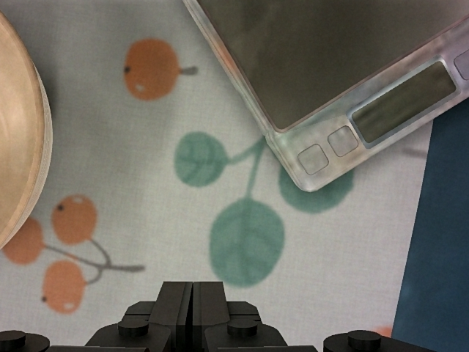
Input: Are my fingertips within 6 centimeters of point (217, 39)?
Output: no
